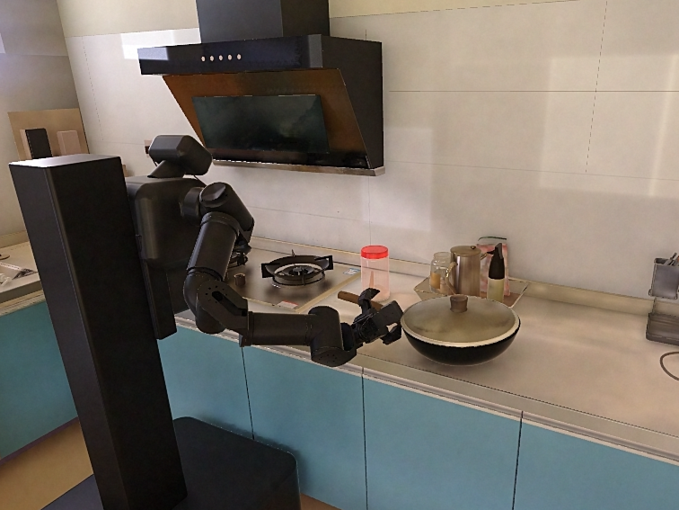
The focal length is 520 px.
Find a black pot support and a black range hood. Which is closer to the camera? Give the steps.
Black pot support: pixel (283, 261), depth ≈ 209.2 cm
Black range hood: pixel (318, 102), depth ≈ 174.6 cm
Comparison: 174.6 < 209.2
Closer to the camera: black range hood
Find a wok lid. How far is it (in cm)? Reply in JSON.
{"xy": [429, 319], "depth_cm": 139.9}
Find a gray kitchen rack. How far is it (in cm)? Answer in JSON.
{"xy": [658, 327], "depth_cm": 159.1}
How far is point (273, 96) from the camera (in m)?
1.816
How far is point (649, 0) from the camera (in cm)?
143.8
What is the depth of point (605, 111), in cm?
157.8
